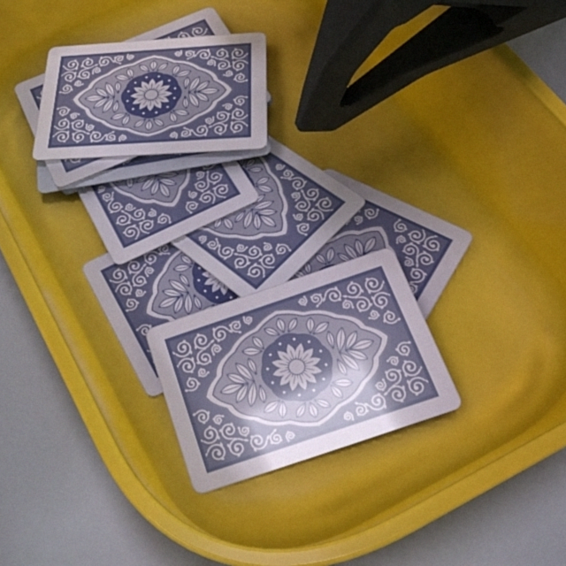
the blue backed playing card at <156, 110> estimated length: 3.4 inches.
